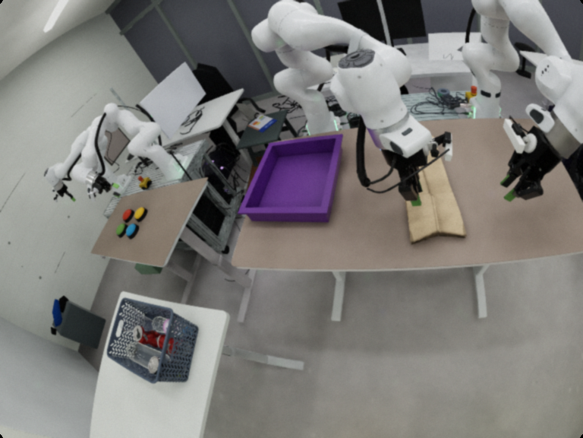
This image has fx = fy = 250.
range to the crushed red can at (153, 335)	66.9 cm
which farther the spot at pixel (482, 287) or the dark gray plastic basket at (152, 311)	the spot at pixel (482, 287)
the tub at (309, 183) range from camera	85.2 cm
